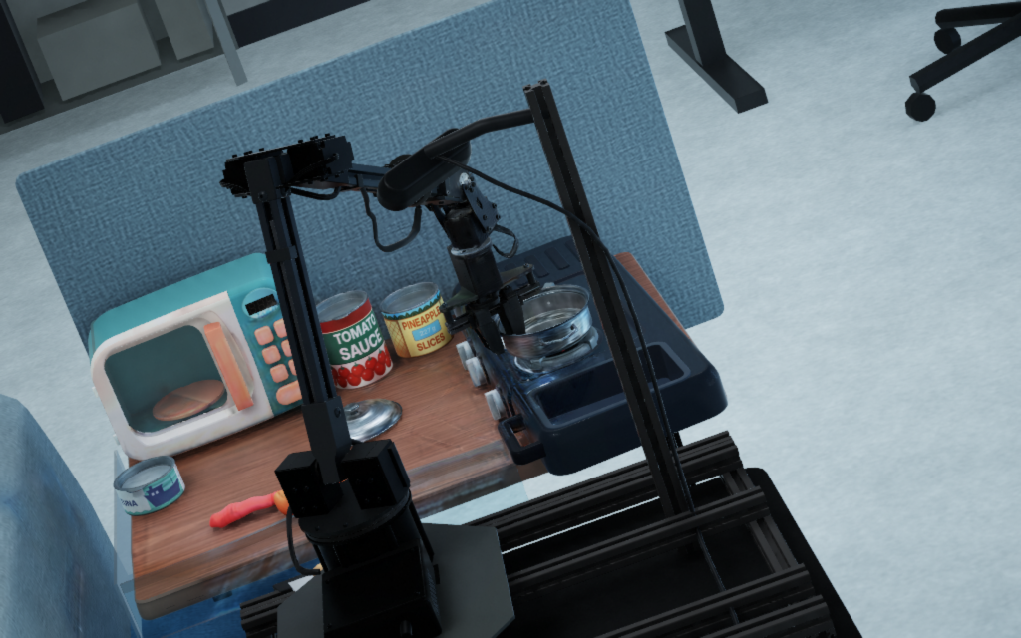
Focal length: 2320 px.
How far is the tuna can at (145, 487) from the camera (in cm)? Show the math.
Actual span ≈ 6.5 cm
Edge pixels: (119, 499), (179, 472)
Apparent span = sqrt((179 - 119)^2 + (499 - 472)^2) = 66 px
Distance = focal length * actual span / apparent span = 2320 * 6.5 / 66 = 228.5 cm
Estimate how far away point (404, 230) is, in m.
2.514
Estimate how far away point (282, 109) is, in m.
2.445
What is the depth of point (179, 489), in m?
2.334
